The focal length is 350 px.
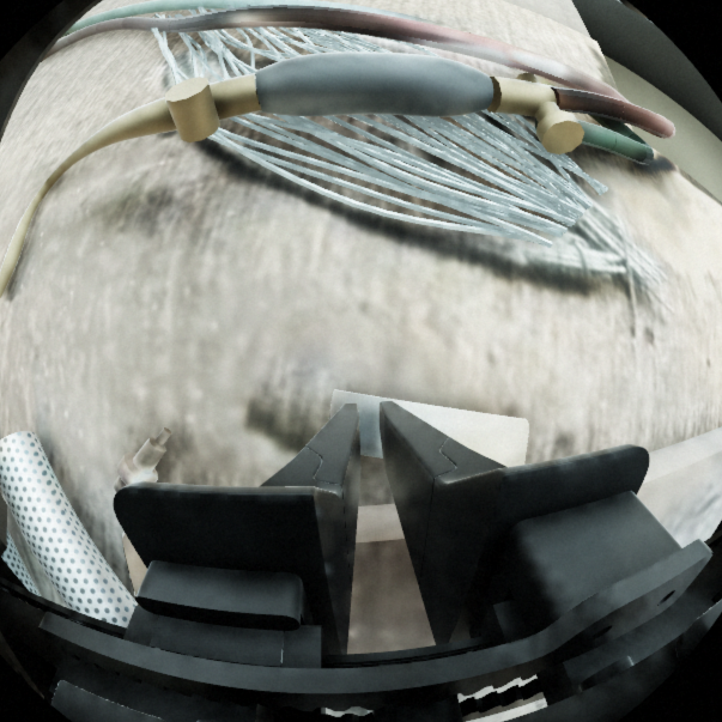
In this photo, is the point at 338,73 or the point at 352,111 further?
the point at 352,111

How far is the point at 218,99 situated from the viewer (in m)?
0.115

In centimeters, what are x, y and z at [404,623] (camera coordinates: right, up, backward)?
(1.4, -8.4, -8.9)

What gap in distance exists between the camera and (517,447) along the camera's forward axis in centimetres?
12.5

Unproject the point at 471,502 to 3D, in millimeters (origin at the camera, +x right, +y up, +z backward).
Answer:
(16, -20, -45)

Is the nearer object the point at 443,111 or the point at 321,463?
the point at 321,463

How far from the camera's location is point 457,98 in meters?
0.130

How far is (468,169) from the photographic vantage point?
5.53 inches

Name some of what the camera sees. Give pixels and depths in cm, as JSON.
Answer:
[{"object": "perforated tube", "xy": [24, 472], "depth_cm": 10.2}, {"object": "welding torch", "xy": [384, 91], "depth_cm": 12.4}, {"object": "hose", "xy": [408, 31], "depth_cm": 12.8}, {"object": "small stepped cylinder", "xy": [133, 471], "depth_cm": 11.4}]

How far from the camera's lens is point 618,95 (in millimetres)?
140

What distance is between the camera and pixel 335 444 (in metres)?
0.076

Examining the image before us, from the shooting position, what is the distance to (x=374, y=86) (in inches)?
4.80

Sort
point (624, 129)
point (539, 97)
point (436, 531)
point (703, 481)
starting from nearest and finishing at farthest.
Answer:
point (436, 531) → point (703, 481) → point (539, 97) → point (624, 129)

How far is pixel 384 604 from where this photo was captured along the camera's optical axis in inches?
3.54

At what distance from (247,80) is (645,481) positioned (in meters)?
0.235

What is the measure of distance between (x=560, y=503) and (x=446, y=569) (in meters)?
0.027

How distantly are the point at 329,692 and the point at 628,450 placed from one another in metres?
0.048

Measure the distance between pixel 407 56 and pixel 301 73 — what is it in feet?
0.166
